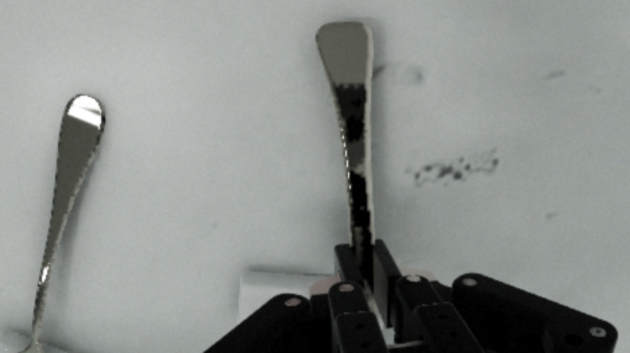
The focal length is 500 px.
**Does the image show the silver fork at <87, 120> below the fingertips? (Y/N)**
N

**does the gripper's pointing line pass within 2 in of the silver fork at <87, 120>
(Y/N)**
N

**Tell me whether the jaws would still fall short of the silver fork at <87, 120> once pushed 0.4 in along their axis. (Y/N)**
Y

